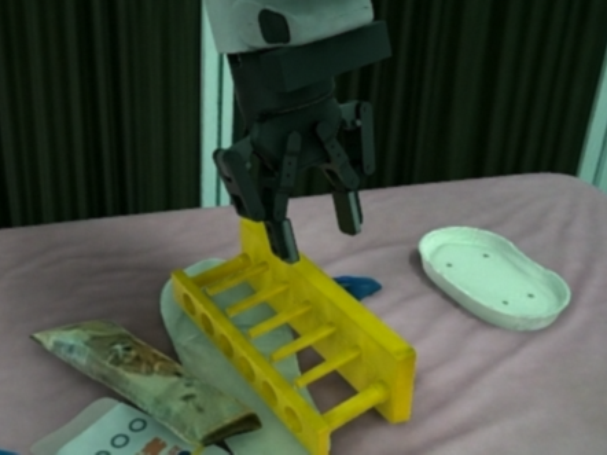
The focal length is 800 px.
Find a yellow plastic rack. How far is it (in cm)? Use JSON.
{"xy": [339, 312], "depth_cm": 62.9}
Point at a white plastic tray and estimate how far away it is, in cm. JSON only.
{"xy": [493, 279], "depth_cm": 80.1}
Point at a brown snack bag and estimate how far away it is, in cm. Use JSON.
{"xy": [107, 345], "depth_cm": 65.1}
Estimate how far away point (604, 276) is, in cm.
83.0
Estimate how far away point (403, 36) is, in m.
1.255
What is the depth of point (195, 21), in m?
1.289
